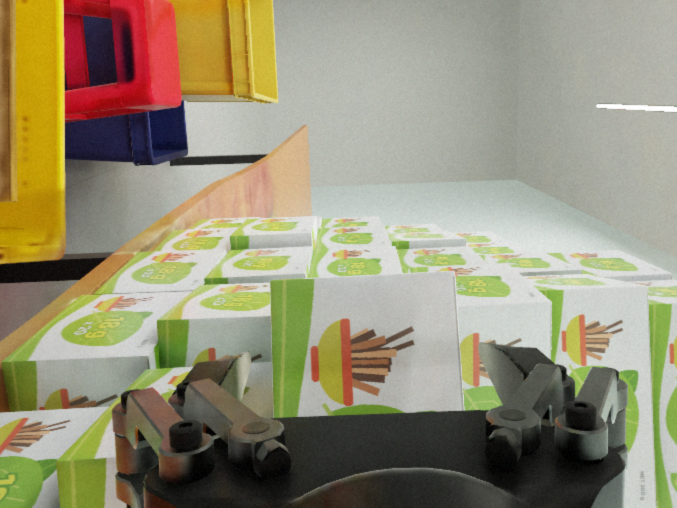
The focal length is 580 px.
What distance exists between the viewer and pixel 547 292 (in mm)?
356

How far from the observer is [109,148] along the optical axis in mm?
1657

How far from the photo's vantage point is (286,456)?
0.114 metres

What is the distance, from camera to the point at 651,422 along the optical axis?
0.359 m

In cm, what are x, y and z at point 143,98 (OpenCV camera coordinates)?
(-40.0, -32.7, 123.1)

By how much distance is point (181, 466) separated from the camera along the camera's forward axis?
112 millimetres

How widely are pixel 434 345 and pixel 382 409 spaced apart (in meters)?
0.031

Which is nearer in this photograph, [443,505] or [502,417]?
[443,505]

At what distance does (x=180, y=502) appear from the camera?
0.350ft

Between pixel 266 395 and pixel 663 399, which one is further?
pixel 663 399

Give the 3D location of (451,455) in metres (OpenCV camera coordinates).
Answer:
(0.023, 0.040, 0.118)

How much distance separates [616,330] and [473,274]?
0.095 m

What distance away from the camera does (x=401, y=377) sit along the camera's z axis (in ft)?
0.731

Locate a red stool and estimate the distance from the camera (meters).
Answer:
(147, 44), 1.212 meters

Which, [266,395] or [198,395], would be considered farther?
[266,395]

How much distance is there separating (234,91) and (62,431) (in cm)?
134.1

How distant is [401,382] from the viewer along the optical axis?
0.223 meters

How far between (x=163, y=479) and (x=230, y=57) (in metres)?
1.509
